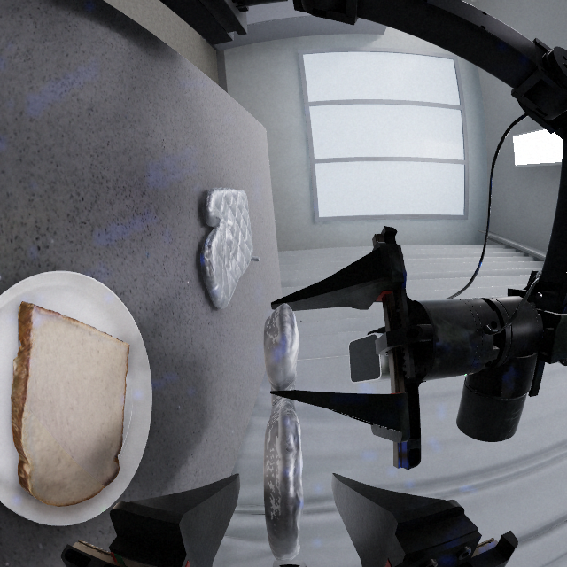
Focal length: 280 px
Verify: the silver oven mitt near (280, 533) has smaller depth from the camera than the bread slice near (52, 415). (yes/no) Yes.
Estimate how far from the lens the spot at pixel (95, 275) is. 0.200 m.
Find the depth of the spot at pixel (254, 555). 0.294 m.
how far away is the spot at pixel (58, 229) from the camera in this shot 0.159 m.
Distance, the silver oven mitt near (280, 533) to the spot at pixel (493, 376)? 0.178 m.
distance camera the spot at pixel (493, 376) 0.160 m.
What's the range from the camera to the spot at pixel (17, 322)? 0.118 m.
